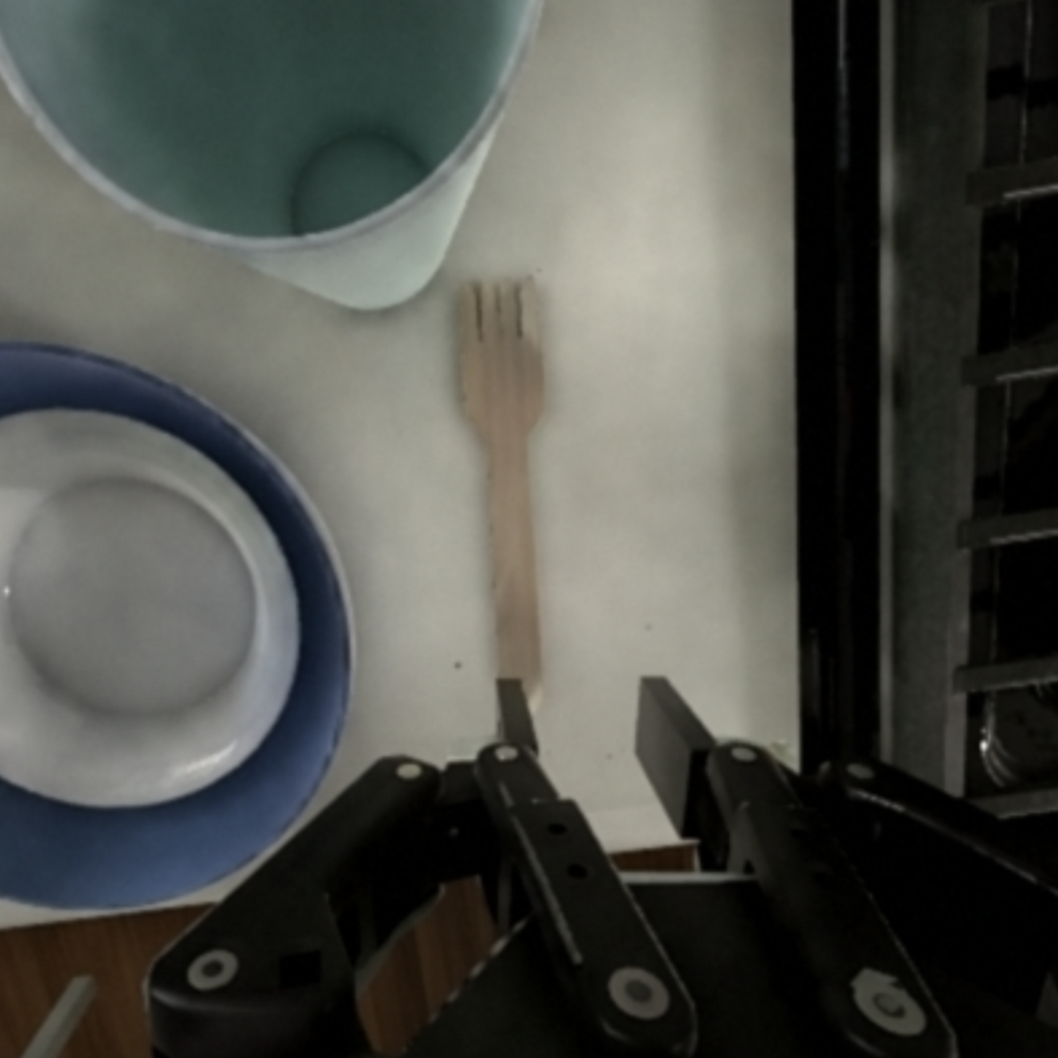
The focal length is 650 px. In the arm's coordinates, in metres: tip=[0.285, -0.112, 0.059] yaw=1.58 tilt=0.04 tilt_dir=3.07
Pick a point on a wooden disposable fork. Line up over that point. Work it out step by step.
Wooden disposable fork: at (518, 380)
Going straight down, the gripper lands at: (538, 627)
Offset right in the picture ≈ -0.009 m
Offset up in the picture ≈ 0.091 m
Picture right, in the arm's axes = (cos(yaw), sin(yaw)) = (cos(1.58), sin(1.58)) = (-0.009, 1.000)
Picture up, in the arm's axes = (-sin(yaw), cos(yaw)) = (-1.000, -0.009)
Move = offset right × picture right + offset up × picture up = -0.009 × (-0.009, 1.000) + 0.091 × (-1.000, -0.009) = (-0.091, -0.010) m
Target = tip + move = (0.285, -0.112) + (-0.091, -0.010) = (0.194, -0.122) m
Length of the move = √((-0.091)² + (-0.010)²) = 0.092 m
Lined up to begin with (within 0.02 m)? 0.092 ≥ 0.02, so no
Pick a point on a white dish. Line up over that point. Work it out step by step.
White dish: at (9, 553)
Going straight down, the gripper lands at: (538, 627)
Offset right in the picture ≈ -0.195 m
Offset up in the picture ≈ 0.031 m
Picture right, in the arm's axes = (cos(yaw), sin(yaw)) = (cos(1.58), sin(1.58)) = (-0.009, 1.000)
Picture up, in the arm's axes = (-sin(yaw), cos(yaw)) = (-1.000, -0.009)
Move = offset right × picture right + offset up × picture up = -0.195 × (-0.009, 1.000) + 0.031 × (-1.000, -0.009) = (-0.029, -0.195) m
Target = tip + move = (0.285, -0.112) + (-0.029, -0.195) = (0.256, -0.307) m
Length of the move = √((-0.029)² + (-0.195)²) = 0.197 m
Lined up to begin with (within 0.02 m)? 0.197 ≥ 0.02, so no
